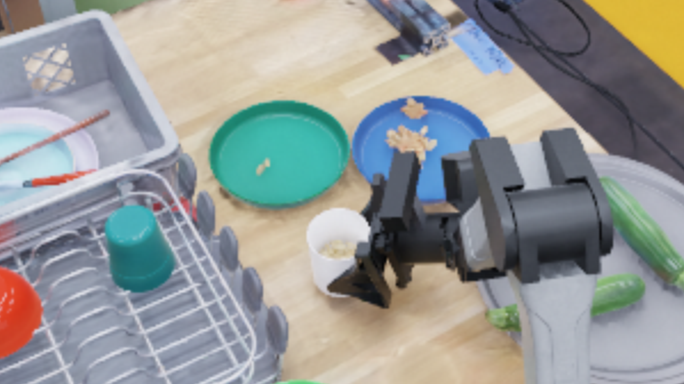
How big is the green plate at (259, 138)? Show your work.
True span ~ 18.6 cm
Edges: (208, 155), (350, 155)
Apparent span = 350 - 208 = 142 px
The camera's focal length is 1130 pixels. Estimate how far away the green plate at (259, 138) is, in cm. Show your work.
Depth = focal length * true span / apparent span = 1130 * 18.6 / 142 = 148.0 cm
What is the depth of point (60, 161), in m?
1.484
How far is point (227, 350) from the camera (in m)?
1.237
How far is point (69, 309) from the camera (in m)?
1.300
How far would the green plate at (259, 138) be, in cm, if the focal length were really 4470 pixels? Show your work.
Depth = focal length * true span / apparent span = 4470 * 18.6 / 142 = 585.5 cm
